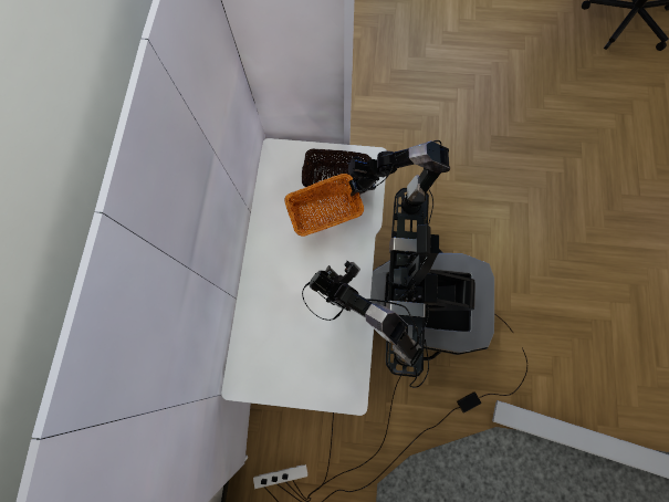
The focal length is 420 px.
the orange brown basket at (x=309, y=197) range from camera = 1.76 metres
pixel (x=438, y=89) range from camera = 2.95 metres
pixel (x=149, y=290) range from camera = 1.04 metres
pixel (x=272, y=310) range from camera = 1.81 metres
